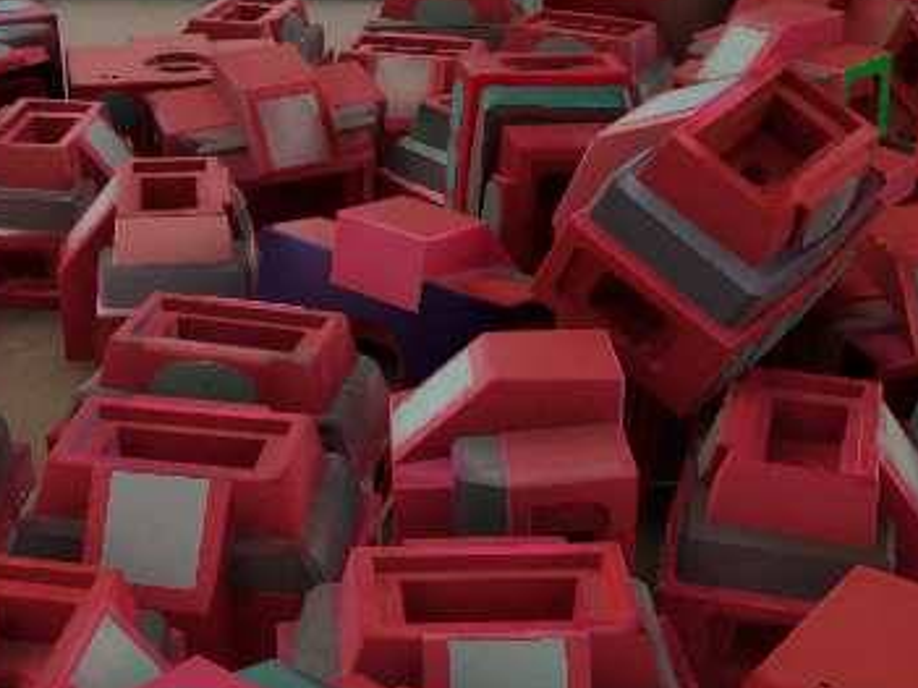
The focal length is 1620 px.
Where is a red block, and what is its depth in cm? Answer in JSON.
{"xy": [712, 265], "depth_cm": 21.3}
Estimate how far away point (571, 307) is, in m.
0.227
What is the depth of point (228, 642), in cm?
20.7
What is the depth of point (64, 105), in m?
0.329
